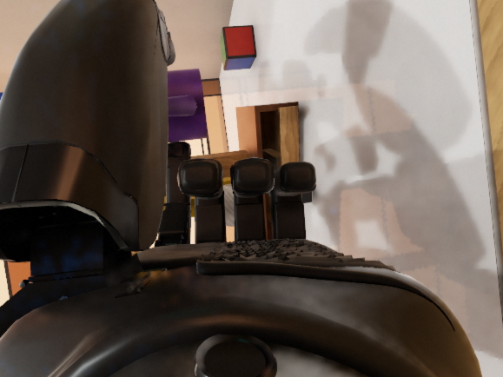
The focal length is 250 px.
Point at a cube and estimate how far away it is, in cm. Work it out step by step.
Location: (241, 48)
Endpoints: (220, 49), (255, 45)
Size in pixels = sqrt((255 - 220)^2 + (49 - 45)^2) = 35 px
Real size: about 4.3 cm
Distance = focal length * real size / size in pixels = 250 * 4.3 / 35 = 30.7 cm
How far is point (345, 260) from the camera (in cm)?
6.3
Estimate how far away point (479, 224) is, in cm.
7.9
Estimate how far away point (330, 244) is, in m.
0.178
